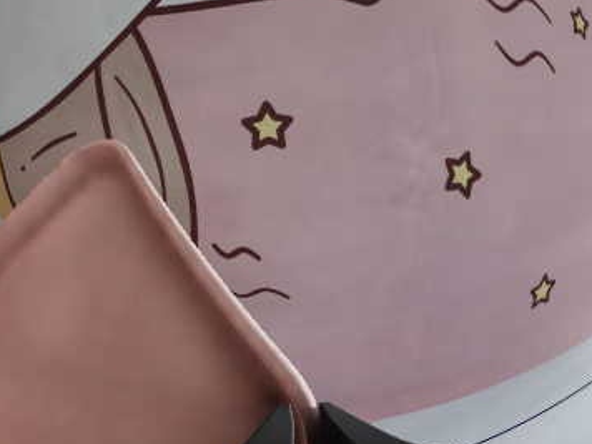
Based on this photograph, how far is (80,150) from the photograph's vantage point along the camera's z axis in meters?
0.124

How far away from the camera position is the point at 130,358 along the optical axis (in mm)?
88

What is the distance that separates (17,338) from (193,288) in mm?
95

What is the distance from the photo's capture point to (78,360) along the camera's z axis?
0.090m

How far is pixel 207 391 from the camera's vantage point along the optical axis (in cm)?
8.0

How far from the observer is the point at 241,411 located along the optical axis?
76mm

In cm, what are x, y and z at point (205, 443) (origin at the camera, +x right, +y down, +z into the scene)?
(-2.4, 6.2, 7.2)

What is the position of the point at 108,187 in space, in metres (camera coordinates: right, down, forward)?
(-0.083, -0.015, 0.126)

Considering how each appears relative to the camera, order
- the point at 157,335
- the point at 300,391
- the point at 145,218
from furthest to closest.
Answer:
the point at 145,218
the point at 157,335
the point at 300,391

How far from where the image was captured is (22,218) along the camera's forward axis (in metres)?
0.121

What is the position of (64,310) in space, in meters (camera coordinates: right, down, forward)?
(-0.090, 0.037, 0.100)

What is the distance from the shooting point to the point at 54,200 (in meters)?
0.128

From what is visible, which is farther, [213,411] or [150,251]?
[150,251]

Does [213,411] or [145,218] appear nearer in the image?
[213,411]

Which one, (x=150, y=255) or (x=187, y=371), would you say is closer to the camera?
(x=187, y=371)

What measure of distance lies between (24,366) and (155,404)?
7.2 centimetres

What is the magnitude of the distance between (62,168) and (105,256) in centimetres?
5.7

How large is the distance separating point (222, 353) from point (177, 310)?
0.068 feet

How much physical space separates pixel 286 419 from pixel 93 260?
0.324 ft

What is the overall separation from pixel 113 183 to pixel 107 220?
1.9cm

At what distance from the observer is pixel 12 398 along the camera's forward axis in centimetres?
8.4

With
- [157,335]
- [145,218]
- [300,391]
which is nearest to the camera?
[300,391]

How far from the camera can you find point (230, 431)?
0.241 ft
